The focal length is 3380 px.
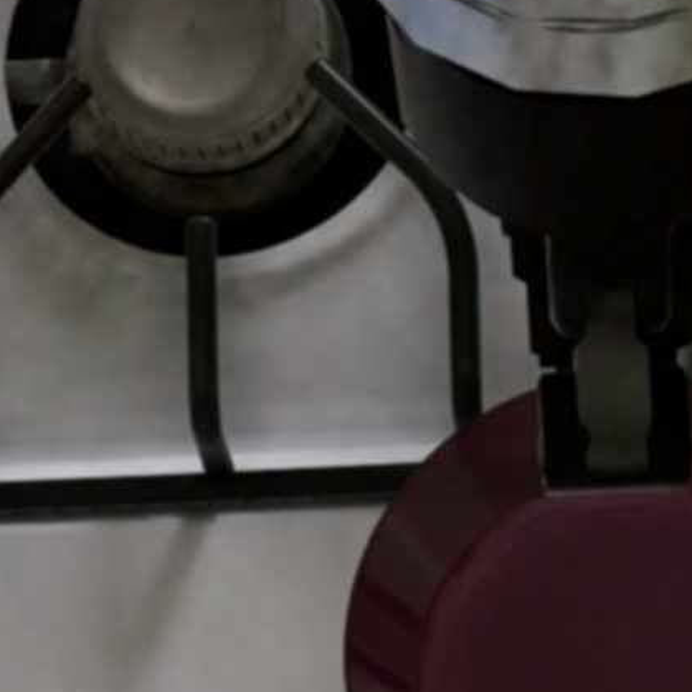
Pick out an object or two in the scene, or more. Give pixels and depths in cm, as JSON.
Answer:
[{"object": "purple bowl", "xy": [661, 664], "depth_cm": 73.6}]

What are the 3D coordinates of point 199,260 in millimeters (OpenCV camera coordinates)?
(-32, -19, 746)

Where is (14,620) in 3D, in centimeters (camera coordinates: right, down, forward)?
(-7.5, 6.2, 75.5)

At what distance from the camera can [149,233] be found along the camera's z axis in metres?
0.864

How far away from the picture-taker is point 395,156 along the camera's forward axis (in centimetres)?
75.0

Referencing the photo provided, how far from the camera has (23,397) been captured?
79.6cm

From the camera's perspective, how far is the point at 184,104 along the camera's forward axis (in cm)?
79.5

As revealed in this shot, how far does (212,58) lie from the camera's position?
798mm

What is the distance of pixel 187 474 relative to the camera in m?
0.761

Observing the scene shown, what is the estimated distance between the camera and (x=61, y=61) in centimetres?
82.7

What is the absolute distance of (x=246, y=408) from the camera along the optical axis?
791mm
